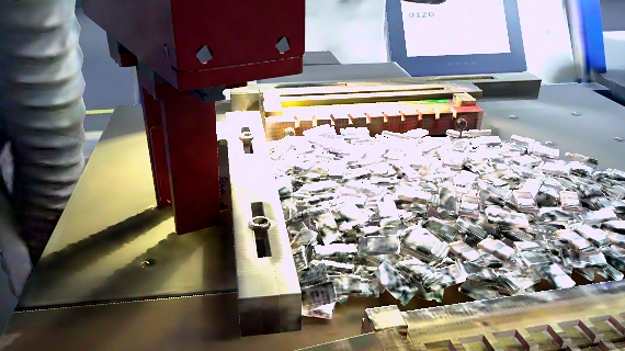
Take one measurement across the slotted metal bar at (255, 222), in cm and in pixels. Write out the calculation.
True span ≈ 2.3 cm
Endpoints: (232, 224), (285, 220)
Apparent span = √((285 − 232)² + (224 − 220)²) = 53 px
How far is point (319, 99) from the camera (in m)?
0.369
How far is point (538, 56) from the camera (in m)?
0.745
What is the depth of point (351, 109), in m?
0.367
